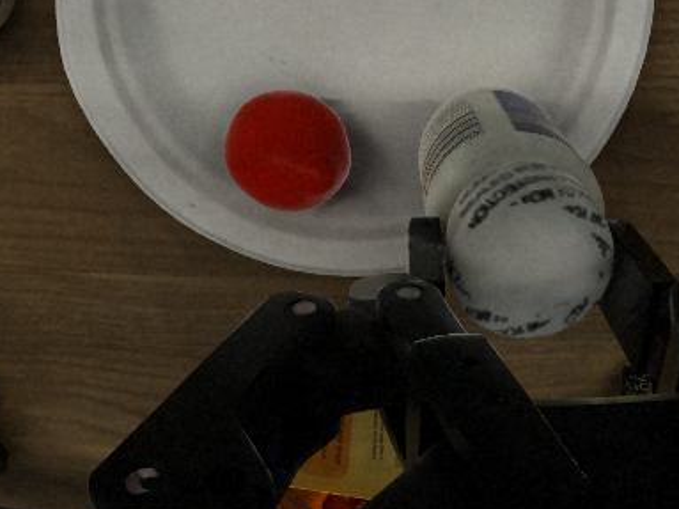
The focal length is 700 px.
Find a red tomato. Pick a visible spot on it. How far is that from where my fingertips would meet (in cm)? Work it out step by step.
Where the fingertips would meet: pixel (518, 250), depth ≈ 17.2 cm
Red tomato: pixel (312, 160), depth ≈ 22.6 cm
Forward = object depth − fingertip depth = 22.6 − 17.2 = 5.4 cm
Right of the fingertips ≈ -5.9 cm
Down from the fingertips ≈ -2.5 cm
Distance = √(forward² + right² + down²) = √(5.4² + (-5.9)² + (-2.5)²) = 8.4 cm
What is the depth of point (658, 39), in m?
0.259
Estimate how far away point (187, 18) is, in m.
0.251
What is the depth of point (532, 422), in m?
0.083
